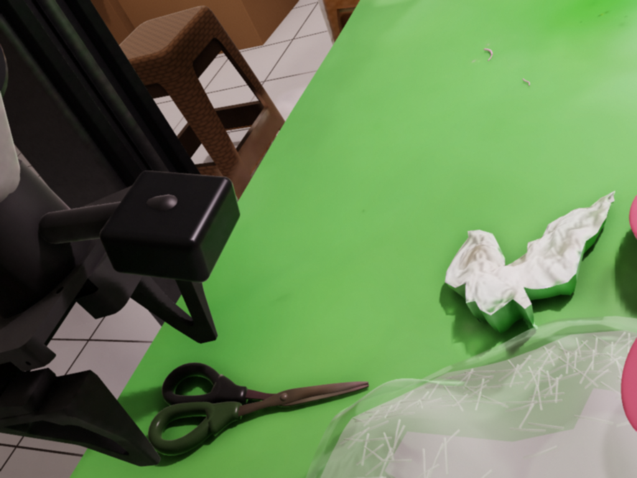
direct distance the surface at (562, 221)–the scissors at (214, 402) - 8.4 inches
closer one (the crumpled white tissue at (492, 281), the surface at (599, 20)) - The crumpled white tissue at (492, 281)
line length the surface at (384, 56) to the crumpled white tissue at (492, 281) - 13.3 inches
the surface at (316, 29) → the surface at (198, 320) length - 88.3 inches
the scissors at (214, 402) depth value - 15.6 inches
more distant of the surface at (198, 320) / the surface at (384, 56) - The surface at (384, 56)
the surface at (223, 456) range from camera - 14.7 inches
nearer the camera, the surface at (562, 221) or the surface at (598, 15) - The surface at (562, 221)
